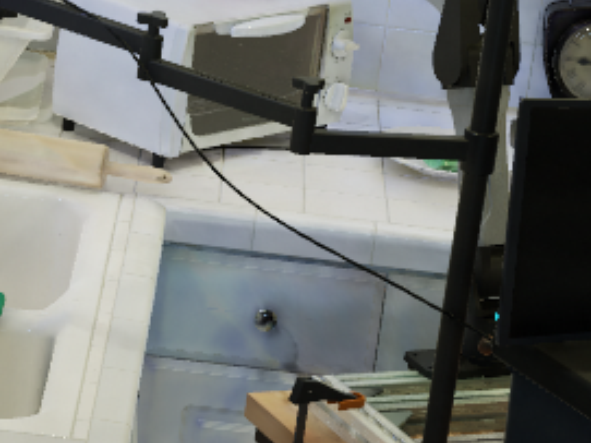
[request] So how far away from us is the point at (428,62) in this picture? (Unit: m) A rough figure will do.
[reply] 4.6 meters
[request] Which lies at the greater depth: the black dial instrument seen at (572,60) or the point at (38,376)?
[reply] the black dial instrument seen at (572,60)
[request] Order the point at (158,304) and the point at (140,350) by distance to the camera: which is closest?
[reply] the point at (140,350)
